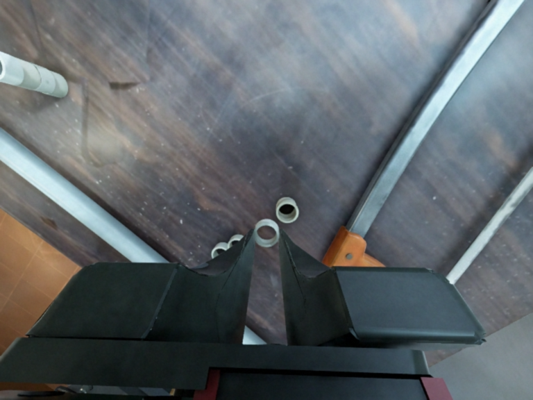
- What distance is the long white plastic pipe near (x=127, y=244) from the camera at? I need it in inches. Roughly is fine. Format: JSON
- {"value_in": 7}
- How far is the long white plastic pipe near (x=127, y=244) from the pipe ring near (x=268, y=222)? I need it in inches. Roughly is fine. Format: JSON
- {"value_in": 6}
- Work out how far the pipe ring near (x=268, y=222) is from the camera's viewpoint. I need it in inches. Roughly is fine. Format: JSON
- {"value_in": 5}
